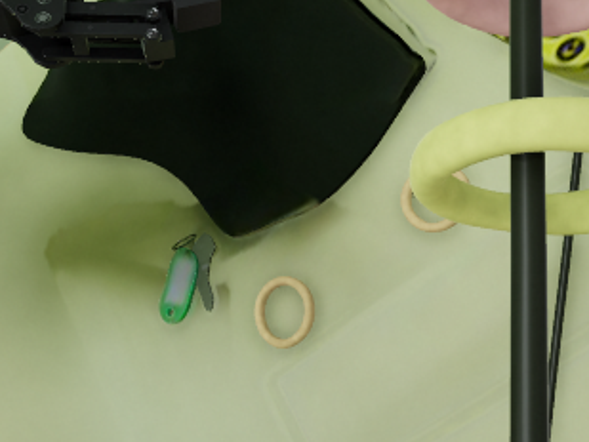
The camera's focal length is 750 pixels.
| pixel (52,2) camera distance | 289 mm |
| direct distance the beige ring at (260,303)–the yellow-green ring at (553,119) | 358 mm |
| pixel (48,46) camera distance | 302 mm |
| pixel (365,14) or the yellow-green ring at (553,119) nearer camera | The yellow-green ring at (553,119) |
